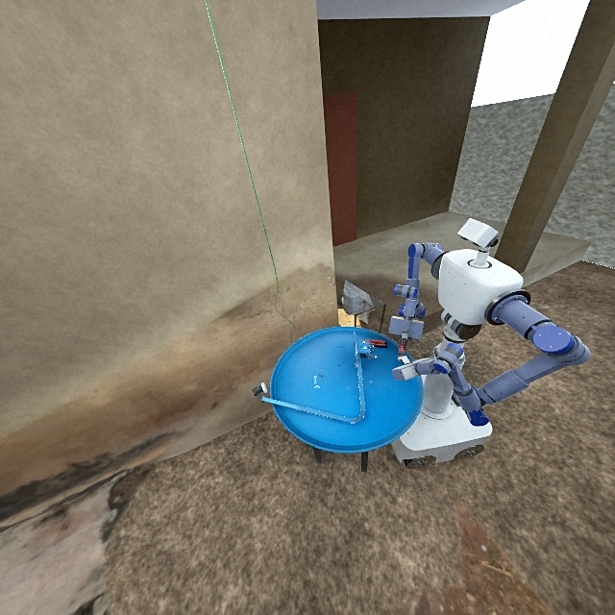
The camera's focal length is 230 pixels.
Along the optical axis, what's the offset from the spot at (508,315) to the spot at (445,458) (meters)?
~0.69 m.
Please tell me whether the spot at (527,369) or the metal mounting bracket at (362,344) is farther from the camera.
The metal mounting bracket at (362,344).
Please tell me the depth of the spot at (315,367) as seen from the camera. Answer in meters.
~1.27 m.
